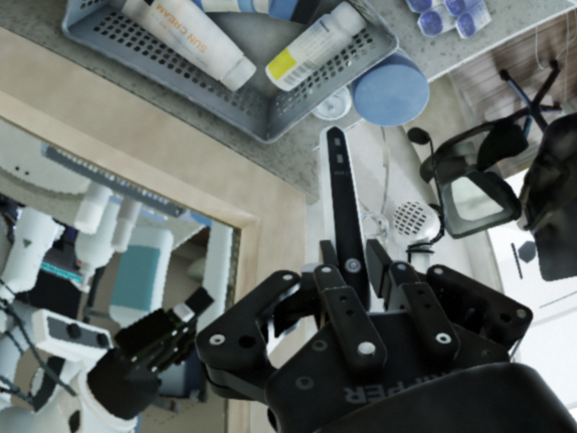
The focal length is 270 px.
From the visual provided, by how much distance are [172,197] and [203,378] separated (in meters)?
0.130

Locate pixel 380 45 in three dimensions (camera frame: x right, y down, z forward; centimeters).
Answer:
(7.0, -13.1, 17.3)

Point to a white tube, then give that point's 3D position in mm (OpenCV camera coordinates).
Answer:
(165, 4), at (-103, -175, 163)

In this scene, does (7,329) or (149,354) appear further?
(149,354)

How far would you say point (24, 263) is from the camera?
102mm

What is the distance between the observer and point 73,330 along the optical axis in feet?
0.367

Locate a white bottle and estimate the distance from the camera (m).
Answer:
(305, 54), 0.201 m

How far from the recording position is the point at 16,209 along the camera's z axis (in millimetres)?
106

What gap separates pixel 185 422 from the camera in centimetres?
13.3

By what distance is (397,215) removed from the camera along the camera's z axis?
459 millimetres

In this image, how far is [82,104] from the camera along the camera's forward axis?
143mm

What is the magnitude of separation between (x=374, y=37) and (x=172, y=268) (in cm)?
23.2

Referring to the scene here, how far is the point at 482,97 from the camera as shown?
1.136 meters

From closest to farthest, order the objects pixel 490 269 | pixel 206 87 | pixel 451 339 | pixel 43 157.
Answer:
1. pixel 451 339
2. pixel 43 157
3. pixel 206 87
4. pixel 490 269

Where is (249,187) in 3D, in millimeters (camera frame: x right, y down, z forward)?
(-34, -25, 235)

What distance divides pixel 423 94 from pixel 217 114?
0.183m

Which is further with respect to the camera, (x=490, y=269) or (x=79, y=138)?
(x=490, y=269)

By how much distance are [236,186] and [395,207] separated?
16.46 inches

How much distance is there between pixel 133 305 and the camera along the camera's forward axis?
14.5 cm
